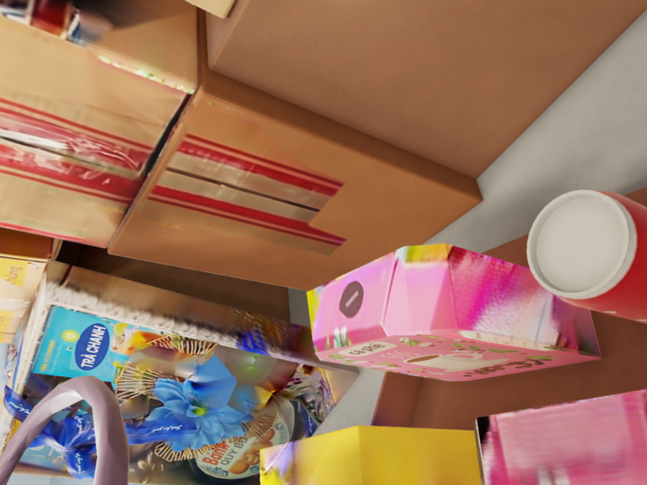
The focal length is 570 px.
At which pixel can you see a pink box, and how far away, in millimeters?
[457,340], 325 millimeters

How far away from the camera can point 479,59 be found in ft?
1.475

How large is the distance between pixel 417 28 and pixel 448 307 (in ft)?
0.724

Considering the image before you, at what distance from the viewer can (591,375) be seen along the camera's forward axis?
15.28 inches

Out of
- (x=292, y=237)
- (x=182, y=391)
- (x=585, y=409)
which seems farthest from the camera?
(x=182, y=391)

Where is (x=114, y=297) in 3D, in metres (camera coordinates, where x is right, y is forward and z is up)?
(-0.202, 0.552, -0.053)

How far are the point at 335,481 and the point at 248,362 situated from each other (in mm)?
362

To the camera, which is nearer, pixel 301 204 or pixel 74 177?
pixel 74 177

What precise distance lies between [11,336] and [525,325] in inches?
22.45

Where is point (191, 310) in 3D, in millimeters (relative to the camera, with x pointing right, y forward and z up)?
(-136, 591, -70)

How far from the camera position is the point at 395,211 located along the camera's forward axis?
0.542 meters

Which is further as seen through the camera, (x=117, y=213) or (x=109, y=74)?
(x=117, y=213)

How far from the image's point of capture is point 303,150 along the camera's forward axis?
0.449 m

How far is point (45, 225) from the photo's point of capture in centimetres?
49.7

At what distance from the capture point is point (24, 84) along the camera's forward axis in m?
0.366

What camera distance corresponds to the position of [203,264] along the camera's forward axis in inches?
22.62

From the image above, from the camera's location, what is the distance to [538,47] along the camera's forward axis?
17.88 inches

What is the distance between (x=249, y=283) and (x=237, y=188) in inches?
12.36
